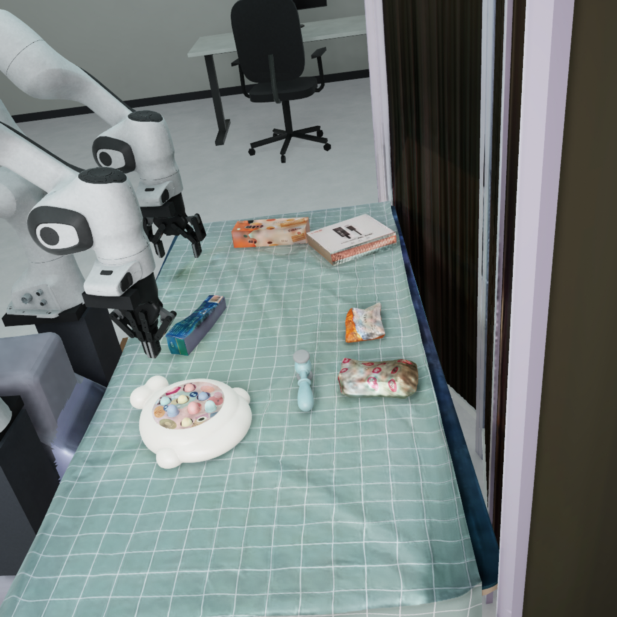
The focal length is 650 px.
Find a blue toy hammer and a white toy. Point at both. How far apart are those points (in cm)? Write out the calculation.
Blue toy hammer: at (302, 354), depth ≈ 130.7 cm
White toy: at (176, 432), depth ≈ 119.3 cm
Gap across the image ≈ 26.7 cm
Depth gap = 130.7 - 119.3 = 11.4 cm
Total distance = √(gap across the image² + depth gap²) = √(26.7² + 11.4²) = 29.0 cm
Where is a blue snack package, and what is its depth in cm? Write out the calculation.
Pixel: (200, 325)
Edge pixels: (188, 316), (207, 333)
Span in the image = √((207 - 188)² + (333 - 316)²) = 25 px
True span ≈ 5.9 cm
Depth = focal length × true span / span in the image = 650 × 5.9 / 25 = 153.4 cm
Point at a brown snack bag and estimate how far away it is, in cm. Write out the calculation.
Pixel: (373, 378)
Edge pixels: (338, 377), (418, 379)
Span in the image = √((418 - 338)² + (379 - 377)²) = 80 px
True span ≈ 15.6 cm
Depth = focal length × true span / span in the image = 650 × 15.6 / 80 = 126.8 cm
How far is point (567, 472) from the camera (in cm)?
66.9
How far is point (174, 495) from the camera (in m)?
1.125
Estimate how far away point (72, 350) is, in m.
1.757
